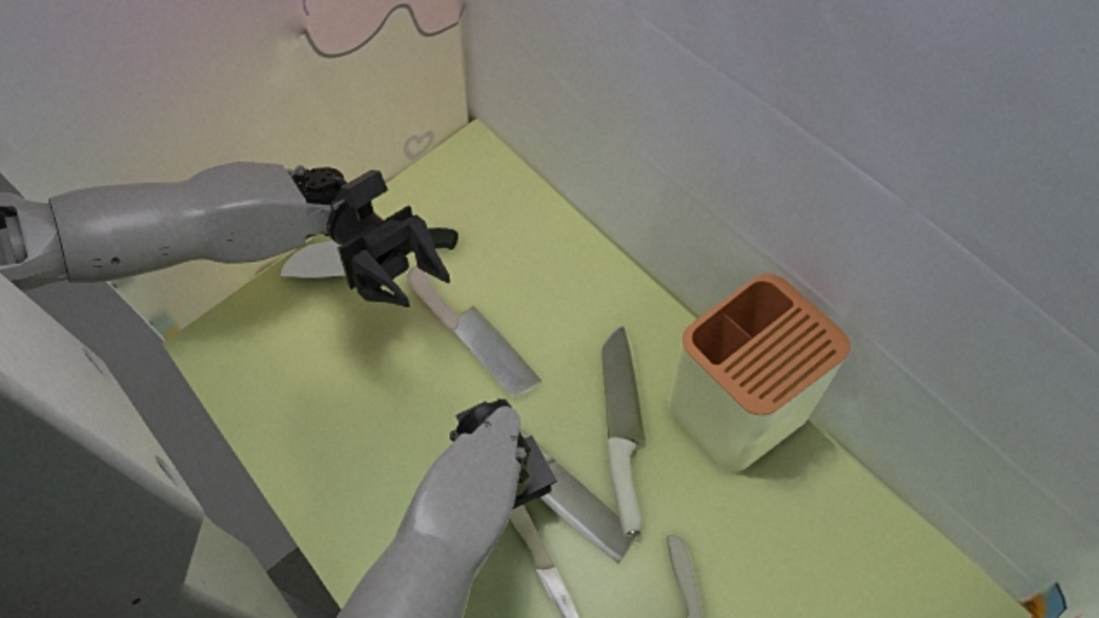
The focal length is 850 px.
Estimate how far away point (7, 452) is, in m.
0.447
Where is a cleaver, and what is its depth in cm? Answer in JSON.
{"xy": [566, 506], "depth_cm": 109.6}
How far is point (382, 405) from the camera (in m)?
1.206
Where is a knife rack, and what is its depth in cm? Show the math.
Location: (726, 355)
Endpoints: (689, 432), (815, 305)
Size in pixels = sqrt((815 - 689)**2 + (432 - 305)**2) = 179 px
Real size ~ 22.6 cm
Distance from the camera = focal length * real size / size in pixels = 850 * 22.6 / 179 = 107.3 cm
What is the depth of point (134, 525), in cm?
57.4
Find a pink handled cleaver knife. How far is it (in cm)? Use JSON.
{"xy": [485, 351], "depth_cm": 120.7}
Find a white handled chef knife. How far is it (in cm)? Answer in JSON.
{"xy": [615, 396], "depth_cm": 114.7}
